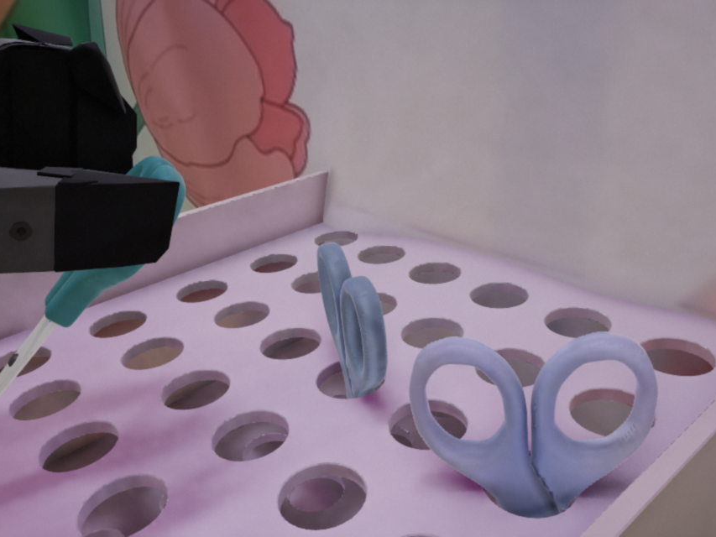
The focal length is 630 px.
camera to the teal scissors at pixel column 59, row 310 distance pls
Use centimeters.
17.7

Check whether the spot at column 463, row 302 lies at a greater depth than the spot at column 601, row 472.
Yes

Which one is less deep in the scene, the spot at column 546, row 338 or the light blue scissors at pixel column 503, row 469?
light blue scissors at pixel column 503, row 469

Which has the larger distance to the camera, the spot at column 619, row 385 or the spot at column 526, row 486?
spot at column 619, row 385

